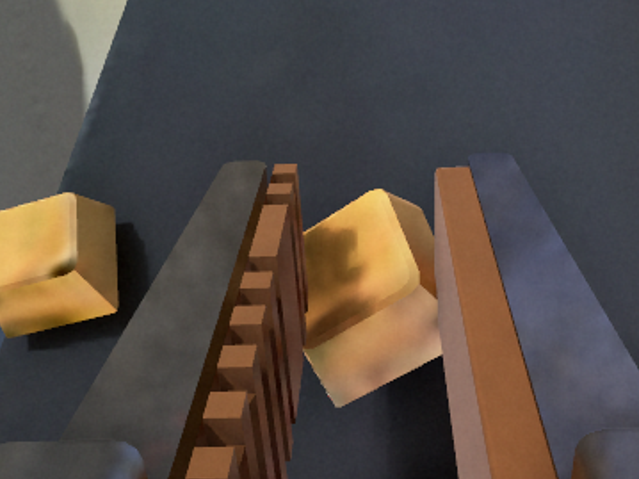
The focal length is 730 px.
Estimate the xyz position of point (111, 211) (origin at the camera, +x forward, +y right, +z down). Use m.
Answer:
(0.111, -0.031, -0.004)

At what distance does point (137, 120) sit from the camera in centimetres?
12.2

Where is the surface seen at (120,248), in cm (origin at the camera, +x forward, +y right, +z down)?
(11.3, -3.0, 0.1)

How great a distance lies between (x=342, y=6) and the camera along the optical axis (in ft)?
0.400

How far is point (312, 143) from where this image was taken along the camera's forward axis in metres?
0.113

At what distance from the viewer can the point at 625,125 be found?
4.02 inches

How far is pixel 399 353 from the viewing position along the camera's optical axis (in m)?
0.073

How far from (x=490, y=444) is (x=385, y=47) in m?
0.090

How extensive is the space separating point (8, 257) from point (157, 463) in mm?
72

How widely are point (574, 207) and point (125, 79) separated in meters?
0.077

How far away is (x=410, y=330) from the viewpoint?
0.070 meters

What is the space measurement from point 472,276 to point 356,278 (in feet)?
0.071

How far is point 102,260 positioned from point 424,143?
4.9cm

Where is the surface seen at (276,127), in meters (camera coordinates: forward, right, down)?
(0.116, -0.007, -0.018)

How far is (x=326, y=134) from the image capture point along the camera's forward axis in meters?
0.113

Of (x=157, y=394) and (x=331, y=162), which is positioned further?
(x=331, y=162)

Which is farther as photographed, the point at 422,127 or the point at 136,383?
the point at 422,127

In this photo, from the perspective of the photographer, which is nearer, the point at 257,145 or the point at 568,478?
the point at 568,478

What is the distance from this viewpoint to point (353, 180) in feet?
0.357

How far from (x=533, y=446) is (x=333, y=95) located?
0.086m

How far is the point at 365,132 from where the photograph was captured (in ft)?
0.366
